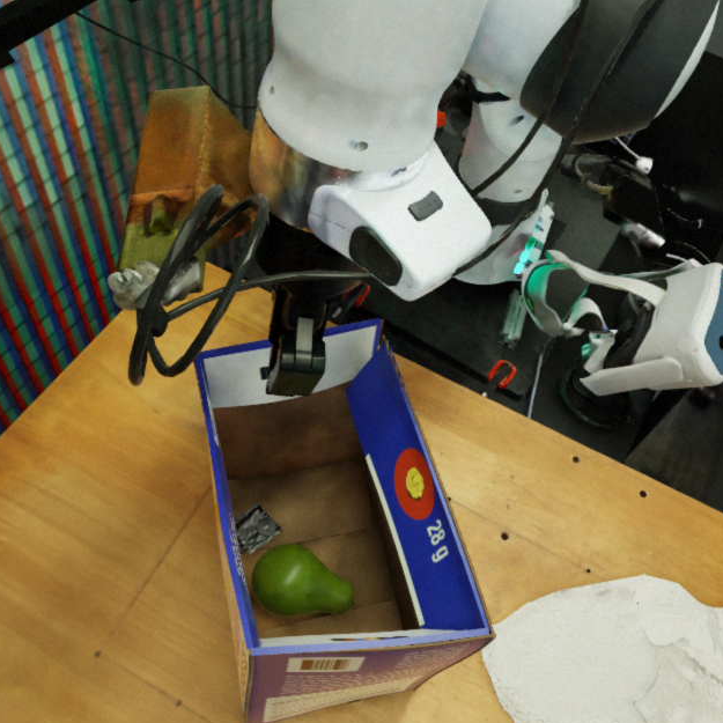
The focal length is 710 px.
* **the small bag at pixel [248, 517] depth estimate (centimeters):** 72
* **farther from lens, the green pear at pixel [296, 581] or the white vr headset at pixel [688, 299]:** white vr headset
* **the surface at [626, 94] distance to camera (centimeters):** 32
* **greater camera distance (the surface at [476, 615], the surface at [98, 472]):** surface at [98, 472]
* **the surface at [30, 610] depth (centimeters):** 65
